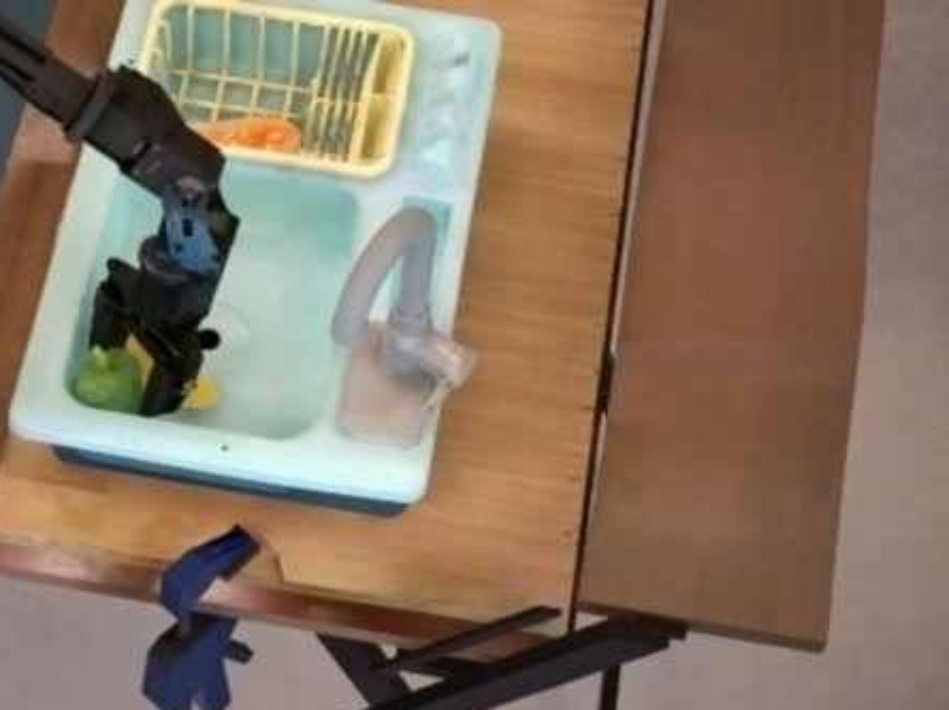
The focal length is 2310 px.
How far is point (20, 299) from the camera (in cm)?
160.5
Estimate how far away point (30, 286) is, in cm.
161.0
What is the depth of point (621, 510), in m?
1.42
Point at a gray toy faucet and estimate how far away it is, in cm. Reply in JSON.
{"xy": [419, 233], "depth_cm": 131.1}
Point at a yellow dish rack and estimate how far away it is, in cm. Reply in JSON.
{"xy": [378, 105], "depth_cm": 158.5}
